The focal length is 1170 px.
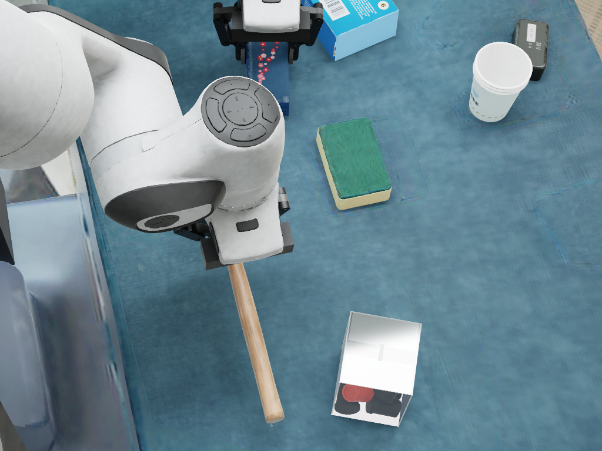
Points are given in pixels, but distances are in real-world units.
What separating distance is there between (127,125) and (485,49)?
1.949ft

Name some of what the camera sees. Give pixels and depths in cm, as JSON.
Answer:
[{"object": "hammer", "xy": [265, 385], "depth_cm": 127.1}, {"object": "white paper cup", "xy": [501, 67], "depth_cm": 150.8}, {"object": "clear box", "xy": [368, 392], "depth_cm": 124.8}]

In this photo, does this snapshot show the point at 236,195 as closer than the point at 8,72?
No

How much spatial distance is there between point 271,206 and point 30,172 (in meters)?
1.234

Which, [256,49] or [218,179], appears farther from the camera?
[256,49]

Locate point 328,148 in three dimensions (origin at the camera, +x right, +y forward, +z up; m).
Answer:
(0.034, 1.460, 0.097)

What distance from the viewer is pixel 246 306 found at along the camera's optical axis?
1300 mm

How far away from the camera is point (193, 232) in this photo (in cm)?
126.3

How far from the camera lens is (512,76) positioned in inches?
59.28

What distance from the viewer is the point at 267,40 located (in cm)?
135.8

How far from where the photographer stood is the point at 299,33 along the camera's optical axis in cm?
134.9

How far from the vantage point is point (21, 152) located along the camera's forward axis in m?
0.820

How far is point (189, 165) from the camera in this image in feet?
3.350

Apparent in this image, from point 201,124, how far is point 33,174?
1.330m

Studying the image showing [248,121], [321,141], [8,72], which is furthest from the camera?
[321,141]

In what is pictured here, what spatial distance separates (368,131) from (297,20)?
0.211m

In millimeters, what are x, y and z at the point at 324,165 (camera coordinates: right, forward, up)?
(29, 1477, 76)

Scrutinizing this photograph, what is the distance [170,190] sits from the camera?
102.8 cm
